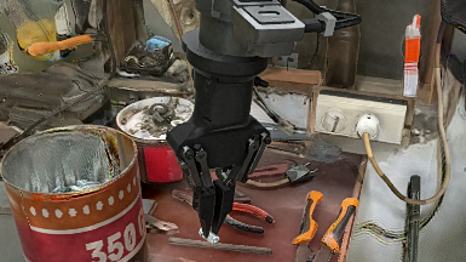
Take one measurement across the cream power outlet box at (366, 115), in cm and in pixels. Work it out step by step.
True size ≈ 15.9 cm
Opposite edges: (312, 108), (411, 122)
Size in the image = sqrt((411 - 312)^2 + (122 - 108)^2) = 100 px
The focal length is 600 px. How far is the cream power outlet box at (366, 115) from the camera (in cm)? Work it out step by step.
Depth = focal length * true size / size in the image = 600 * 15.9 / 100 = 95.4 cm
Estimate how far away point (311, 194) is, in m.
0.871
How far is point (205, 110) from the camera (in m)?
0.500
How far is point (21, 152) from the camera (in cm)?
70.4
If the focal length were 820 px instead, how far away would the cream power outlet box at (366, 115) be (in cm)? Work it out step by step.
Depth = focal length * true size / size in the image = 820 * 15.9 / 100 = 130.4 cm
